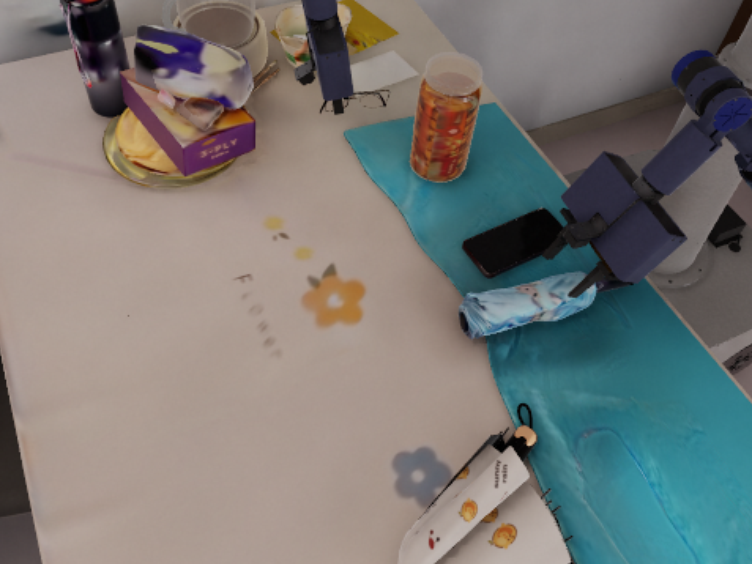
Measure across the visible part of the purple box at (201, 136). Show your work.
Real size: about 21.7 cm
Opposite edges: (132, 112), (247, 152)
Size in the image = sqrt((247 - 132)^2 + (152 - 112)^2) = 122 px
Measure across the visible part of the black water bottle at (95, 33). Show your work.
Real size: about 8.2 cm
Opposite edges: (71, 41), (120, 26)
Size in the image = sqrt((120 - 71)^2 + (41 - 26)^2) = 51 px
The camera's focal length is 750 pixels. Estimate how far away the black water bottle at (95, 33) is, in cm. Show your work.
Distance from the camera = focal length * real size / size in the image = 750 * 8.2 / 51 = 120.6 cm
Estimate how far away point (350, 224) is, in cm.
121.9
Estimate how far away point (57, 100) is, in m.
1.367
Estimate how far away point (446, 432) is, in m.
1.000
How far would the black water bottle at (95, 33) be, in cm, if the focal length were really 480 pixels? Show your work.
Distance from the camera = focal length * real size / size in the image = 480 * 8.2 / 51 = 77.2 cm
